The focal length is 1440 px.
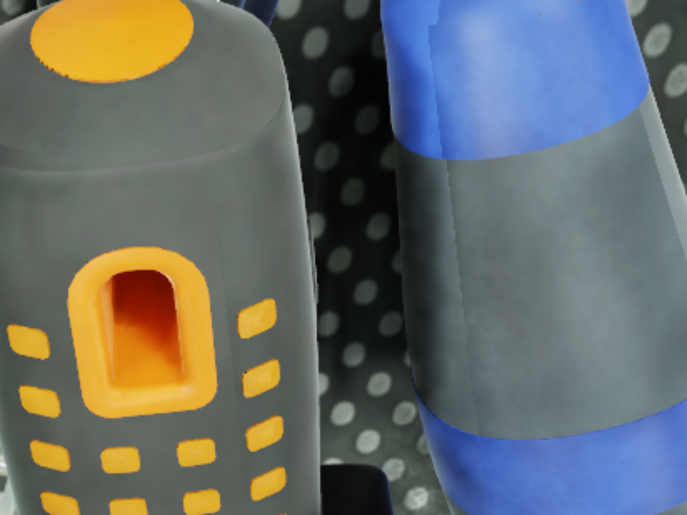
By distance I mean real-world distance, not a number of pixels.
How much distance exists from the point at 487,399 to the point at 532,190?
0.076ft

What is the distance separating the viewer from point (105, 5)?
0.12 meters

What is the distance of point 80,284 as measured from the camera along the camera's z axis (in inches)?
4.34

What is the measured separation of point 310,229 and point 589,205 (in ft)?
0.13

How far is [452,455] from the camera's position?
0.15m

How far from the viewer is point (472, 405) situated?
0.15m

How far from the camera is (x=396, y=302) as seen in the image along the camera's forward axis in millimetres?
177

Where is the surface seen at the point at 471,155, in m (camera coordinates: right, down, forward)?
(0.012, -0.010, 0.136)

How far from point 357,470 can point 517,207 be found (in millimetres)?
31

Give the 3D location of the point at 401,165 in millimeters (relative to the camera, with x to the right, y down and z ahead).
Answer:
(6, -9, 145)

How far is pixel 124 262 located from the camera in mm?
110

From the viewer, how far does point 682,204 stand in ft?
0.48

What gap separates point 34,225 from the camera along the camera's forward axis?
10.8cm

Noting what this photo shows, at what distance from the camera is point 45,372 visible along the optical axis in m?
0.12

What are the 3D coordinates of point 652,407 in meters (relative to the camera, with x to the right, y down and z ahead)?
(0.031, 0.015, 0.146)
